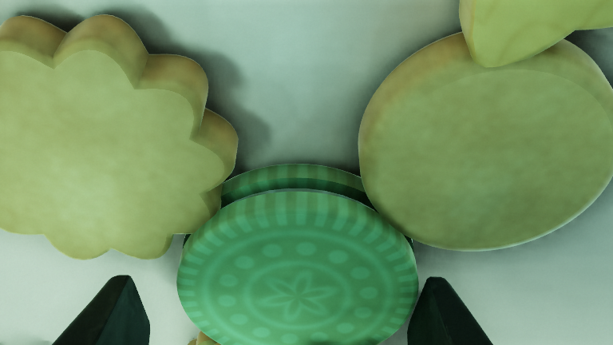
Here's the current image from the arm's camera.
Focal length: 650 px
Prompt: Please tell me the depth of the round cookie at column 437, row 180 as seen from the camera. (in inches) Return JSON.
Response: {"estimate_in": 3.7}

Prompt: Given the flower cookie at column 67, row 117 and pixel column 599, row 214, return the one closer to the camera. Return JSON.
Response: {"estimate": "flower cookie at column 67, row 117"}

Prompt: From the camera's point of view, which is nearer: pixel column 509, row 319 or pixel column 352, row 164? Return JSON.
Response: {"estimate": "pixel column 352, row 164"}

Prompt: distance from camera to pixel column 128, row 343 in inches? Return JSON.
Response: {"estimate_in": 4.2}

